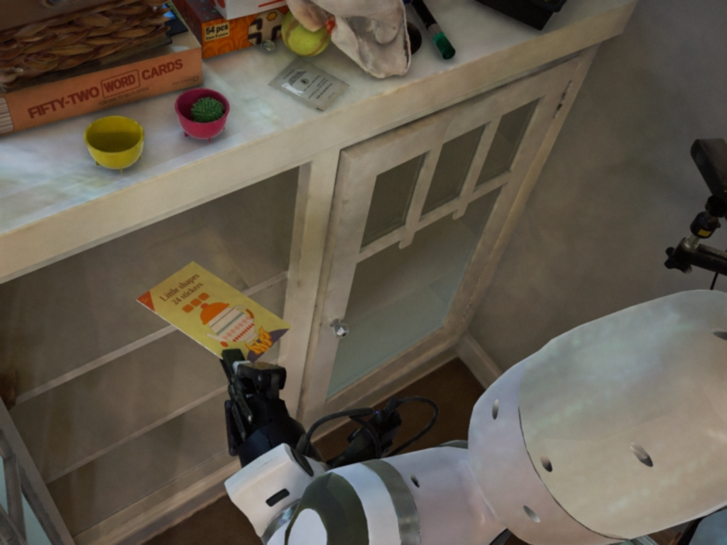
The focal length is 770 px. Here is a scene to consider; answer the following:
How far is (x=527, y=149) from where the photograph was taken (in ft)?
4.568

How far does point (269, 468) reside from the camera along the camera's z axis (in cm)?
64.5

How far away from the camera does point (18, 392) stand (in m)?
1.063

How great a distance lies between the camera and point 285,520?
66.3cm

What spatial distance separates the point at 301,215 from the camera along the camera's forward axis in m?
1.122

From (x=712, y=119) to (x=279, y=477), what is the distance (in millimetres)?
880

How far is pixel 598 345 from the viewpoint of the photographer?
36.4 cm

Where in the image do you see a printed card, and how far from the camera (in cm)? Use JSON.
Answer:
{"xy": [194, 290], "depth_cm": 89.2}

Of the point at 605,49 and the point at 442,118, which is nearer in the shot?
the point at 442,118

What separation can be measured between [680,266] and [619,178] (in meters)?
0.364

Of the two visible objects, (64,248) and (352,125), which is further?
(352,125)

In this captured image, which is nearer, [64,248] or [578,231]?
[64,248]

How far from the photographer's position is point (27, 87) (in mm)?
784

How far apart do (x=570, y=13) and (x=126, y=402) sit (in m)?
0.984

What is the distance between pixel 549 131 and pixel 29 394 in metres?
0.964

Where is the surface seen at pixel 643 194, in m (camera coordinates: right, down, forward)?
(0.481, -0.134, 1.323)

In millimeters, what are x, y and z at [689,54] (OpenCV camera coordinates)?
(484, -325, 1145)

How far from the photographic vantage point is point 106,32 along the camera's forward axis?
789mm

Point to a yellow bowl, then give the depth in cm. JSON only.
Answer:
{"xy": [107, 135], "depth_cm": 83.0}

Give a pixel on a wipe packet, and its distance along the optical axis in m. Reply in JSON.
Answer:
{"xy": [319, 91], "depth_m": 0.937}
